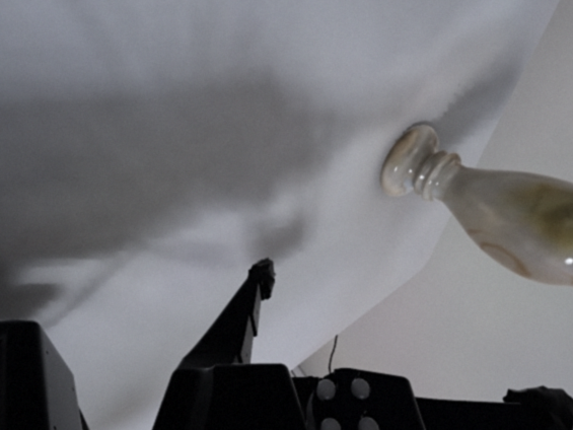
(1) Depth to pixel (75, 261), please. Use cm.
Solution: 14.2
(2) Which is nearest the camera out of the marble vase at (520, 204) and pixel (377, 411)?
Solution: pixel (377, 411)
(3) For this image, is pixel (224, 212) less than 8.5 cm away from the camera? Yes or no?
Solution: No
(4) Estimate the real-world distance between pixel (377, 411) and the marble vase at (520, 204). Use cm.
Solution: 18.3
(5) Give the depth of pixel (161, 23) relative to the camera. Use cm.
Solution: 11.2
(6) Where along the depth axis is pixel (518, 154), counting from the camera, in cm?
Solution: 61.3
